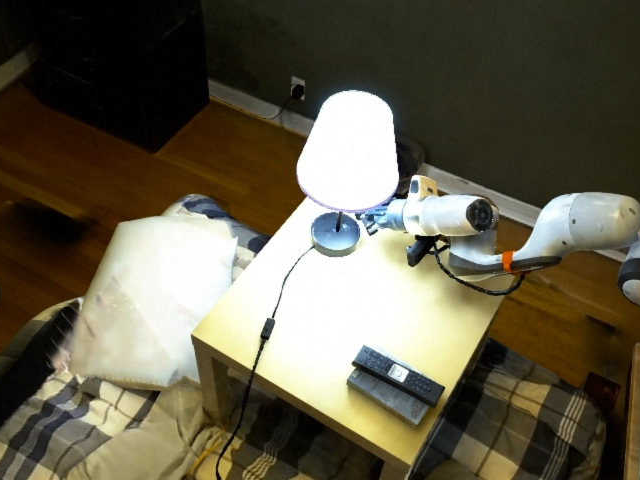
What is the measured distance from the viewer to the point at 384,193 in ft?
5.002

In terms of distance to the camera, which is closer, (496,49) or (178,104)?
(496,49)

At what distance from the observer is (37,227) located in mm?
3110

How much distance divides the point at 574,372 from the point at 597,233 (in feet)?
5.398

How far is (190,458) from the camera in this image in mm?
1827

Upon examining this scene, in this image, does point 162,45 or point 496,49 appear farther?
point 162,45

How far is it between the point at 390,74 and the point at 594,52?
845 millimetres

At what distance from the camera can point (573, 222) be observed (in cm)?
135.2

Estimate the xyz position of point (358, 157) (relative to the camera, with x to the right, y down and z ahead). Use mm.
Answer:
(76, -164, 1433)

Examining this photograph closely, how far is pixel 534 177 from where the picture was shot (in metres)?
3.109

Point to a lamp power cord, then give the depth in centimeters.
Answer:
(265,332), 158.3 centimeters

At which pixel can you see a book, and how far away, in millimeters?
(402, 408), 1470 millimeters

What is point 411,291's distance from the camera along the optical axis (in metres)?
1.688

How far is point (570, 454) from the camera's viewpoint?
6.146 ft

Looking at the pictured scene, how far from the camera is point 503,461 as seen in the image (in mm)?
1842

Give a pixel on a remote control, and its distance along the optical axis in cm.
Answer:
[392, 374], 149.0 cm

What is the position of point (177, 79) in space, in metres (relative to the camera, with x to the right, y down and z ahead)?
(-0.657, -0.740, 3.295)

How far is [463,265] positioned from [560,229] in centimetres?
23.7

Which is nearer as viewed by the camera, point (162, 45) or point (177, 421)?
point (177, 421)

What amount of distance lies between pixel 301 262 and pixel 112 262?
2.204 ft
